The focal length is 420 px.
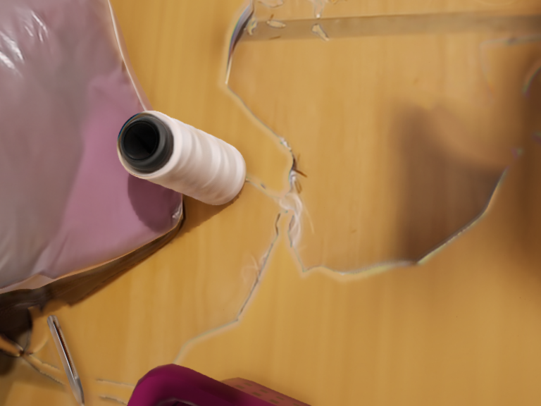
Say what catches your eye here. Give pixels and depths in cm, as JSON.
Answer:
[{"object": "slender rod", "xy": [60, 347], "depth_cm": 35.0}, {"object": "thread cone", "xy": [171, 156], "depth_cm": 22.8}]

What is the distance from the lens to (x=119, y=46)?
0.314 metres

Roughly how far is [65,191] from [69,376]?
0.185m

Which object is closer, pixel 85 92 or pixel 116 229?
pixel 85 92

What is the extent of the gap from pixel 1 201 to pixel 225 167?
133 millimetres

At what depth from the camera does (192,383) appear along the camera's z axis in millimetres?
228

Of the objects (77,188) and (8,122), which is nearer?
(8,122)

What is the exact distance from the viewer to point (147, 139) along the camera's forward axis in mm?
253

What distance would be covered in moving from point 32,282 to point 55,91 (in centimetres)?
13.8

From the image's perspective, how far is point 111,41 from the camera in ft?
0.969

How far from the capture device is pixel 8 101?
0.226m

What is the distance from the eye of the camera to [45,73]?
24.5 centimetres

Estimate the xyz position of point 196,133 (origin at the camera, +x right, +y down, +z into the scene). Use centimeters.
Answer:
(-4.6, -4.3, 25.7)

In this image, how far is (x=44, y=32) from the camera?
0.831 feet

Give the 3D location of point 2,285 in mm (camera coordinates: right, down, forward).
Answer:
(-173, 54, 269)

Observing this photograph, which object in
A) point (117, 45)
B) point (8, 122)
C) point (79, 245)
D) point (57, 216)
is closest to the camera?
point (8, 122)

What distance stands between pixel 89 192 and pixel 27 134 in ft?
0.170

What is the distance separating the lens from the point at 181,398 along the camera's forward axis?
9.00 inches
